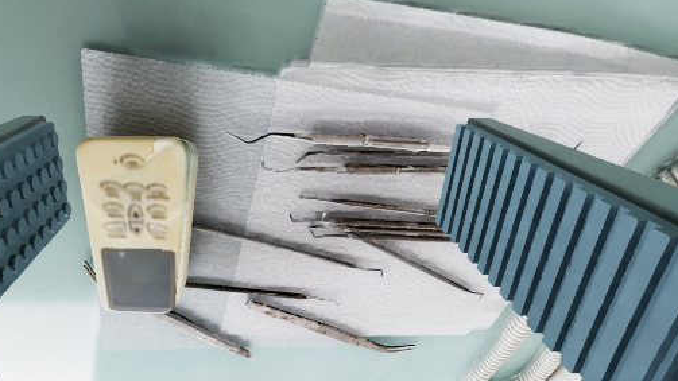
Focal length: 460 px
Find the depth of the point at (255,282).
29.3 centimeters

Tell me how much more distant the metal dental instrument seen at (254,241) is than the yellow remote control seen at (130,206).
6.5 centimeters

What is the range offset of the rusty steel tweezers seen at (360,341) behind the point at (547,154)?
28.5 centimeters

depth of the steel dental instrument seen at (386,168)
25.6 centimeters

